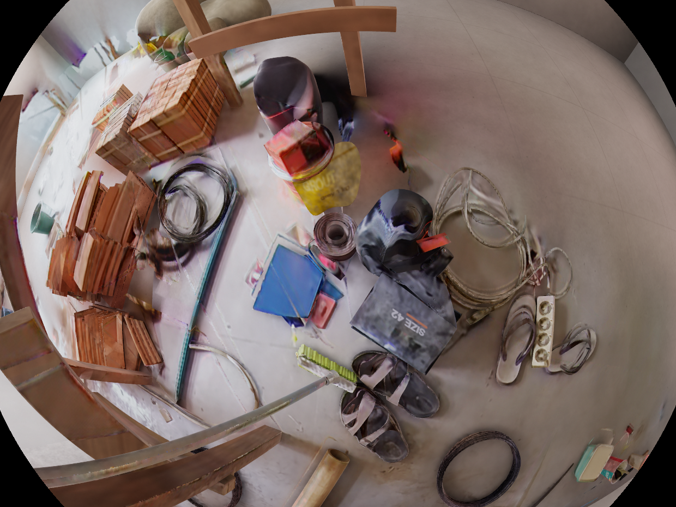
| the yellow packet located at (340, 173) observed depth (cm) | 58.0 |
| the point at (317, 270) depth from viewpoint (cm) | 65.2 |
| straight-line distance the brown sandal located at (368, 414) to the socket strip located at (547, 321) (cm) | 54.8 |
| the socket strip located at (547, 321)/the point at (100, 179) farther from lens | point at (100, 179) |
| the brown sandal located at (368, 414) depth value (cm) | 52.2 |
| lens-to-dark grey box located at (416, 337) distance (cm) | 50.0 |
